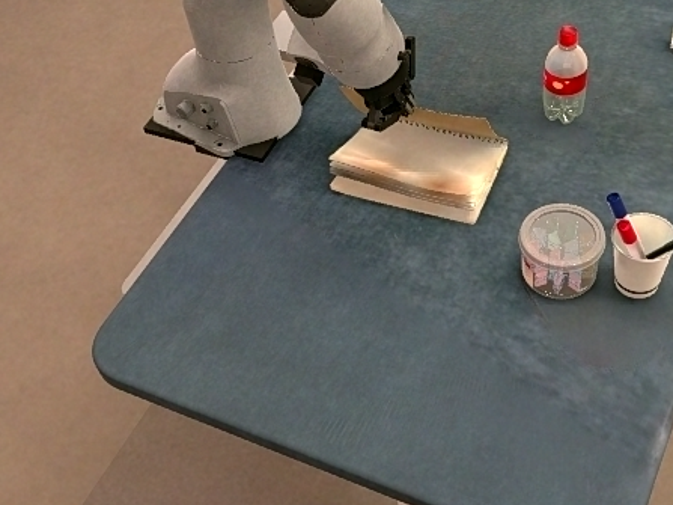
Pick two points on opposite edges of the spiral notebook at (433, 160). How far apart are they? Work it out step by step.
True size ≈ 20.9 cm
Opposite edges: (349, 140), (496, 175)
Size in pixels = √((496 - 349)² + (175 - 140)²) = 151 px
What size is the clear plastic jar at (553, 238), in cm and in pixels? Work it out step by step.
True size ≈ 9.9 cm
Opposite edges: (517, 238), (604, 238)
Size in pixels = 604 - 517 = 87 px
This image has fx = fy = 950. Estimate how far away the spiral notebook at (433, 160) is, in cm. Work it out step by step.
Distance from the camera = focal length × true size / size in pixels = 950 × 20.9 / 151 = 131.5 cm
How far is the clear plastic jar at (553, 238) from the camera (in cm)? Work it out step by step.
Distance from the camera = focal length × true size / size in pixels = 950 × 9.9 / 87 = 108.1 cm
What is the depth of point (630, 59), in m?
1.402
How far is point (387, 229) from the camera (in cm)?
123.5
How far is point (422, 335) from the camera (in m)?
1.121
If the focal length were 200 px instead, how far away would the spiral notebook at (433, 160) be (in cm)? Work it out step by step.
Distance from the camera = focal length × true size / size in pixels = 200 × 20.9 / 151 = 27.7 cm
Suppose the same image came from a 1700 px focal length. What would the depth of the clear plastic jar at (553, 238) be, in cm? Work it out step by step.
Distance from the camera = focal length × true size / size in pixels = 1700 × 9.9 / 87 = 193.4 cm
